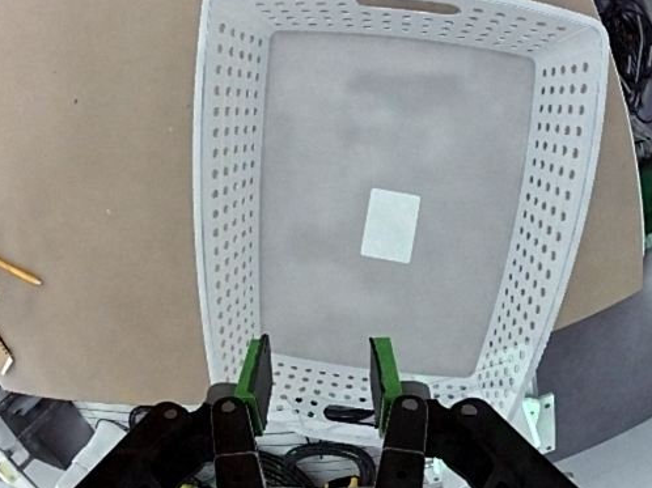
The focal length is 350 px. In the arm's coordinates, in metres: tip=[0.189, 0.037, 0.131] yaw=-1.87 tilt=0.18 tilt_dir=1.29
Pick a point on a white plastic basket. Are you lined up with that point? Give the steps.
White plastic basket: pixel (358, 153)
Spot straight below the gripper: (352, 254)
Offset right in the picture ≈ 0.002 m
Offset up in the picture ≈ 0.074 m
Picture right, in the arm's axes = (cos(yaw), sin(yaw)) = (cos(-1.87), sin(-1.87)) = (-0.295, -0.956)
Picture up, in the arm's axes = (-sin(yaw), cos(yaw)) = (0.956, -0.295)
Move = offset right × picture right + offset up × picture up = 0.002 × (-0.295, -0.956) + 0.074 × (0.956, -0.295) = (0.070, -0.024) m
New position = tip + move = (0.189, 0.037) + (0.070, -0.024) = (0.259, 0.013) m
Length of the move = √(0.070² + (-0.024)²) = 0.074 m
Lined up (within 0.02 m)? 0.074 ≥ 0.02, so no
